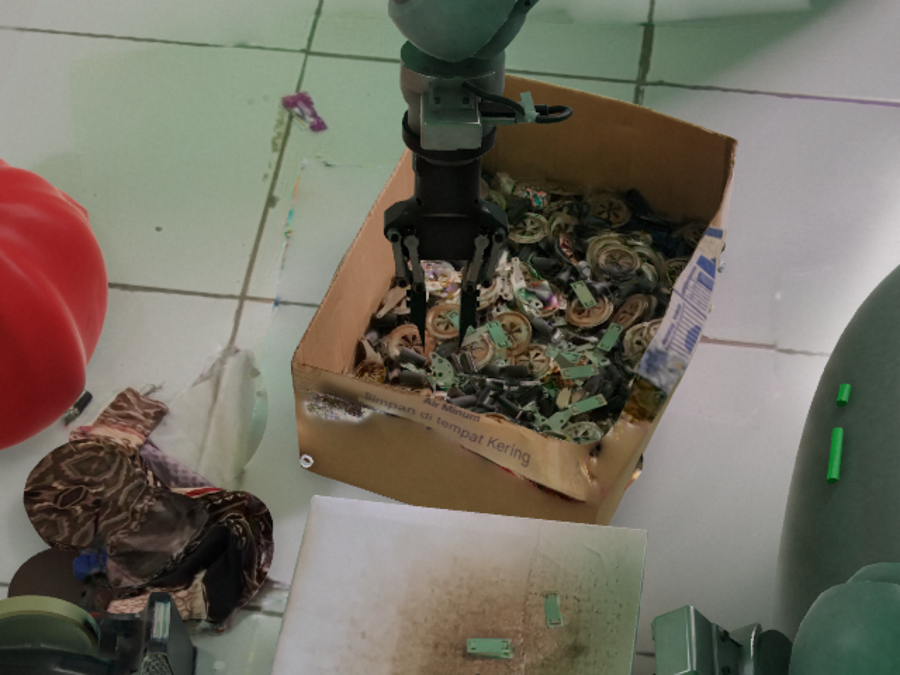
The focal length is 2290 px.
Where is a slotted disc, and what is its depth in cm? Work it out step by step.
Pixel: (599, 263)
Opposite edges: (595, 262), (640, 262)
Apparent size = 640 − 595 = 45 px
Actual size ≈ 3.7 cm
Distance = focal length × actual size / apparent size = 2290 × 3.7 / 45 = 188.3 cm
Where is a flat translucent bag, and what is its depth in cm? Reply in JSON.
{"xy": [228, 442], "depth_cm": 176.6}
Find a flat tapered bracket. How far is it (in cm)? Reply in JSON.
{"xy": [438, 367], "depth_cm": 178.3}
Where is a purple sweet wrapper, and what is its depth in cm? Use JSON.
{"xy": [304, 106], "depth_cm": 201.7}
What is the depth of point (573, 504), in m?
1.652
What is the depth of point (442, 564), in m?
1.552
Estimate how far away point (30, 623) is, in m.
1.568
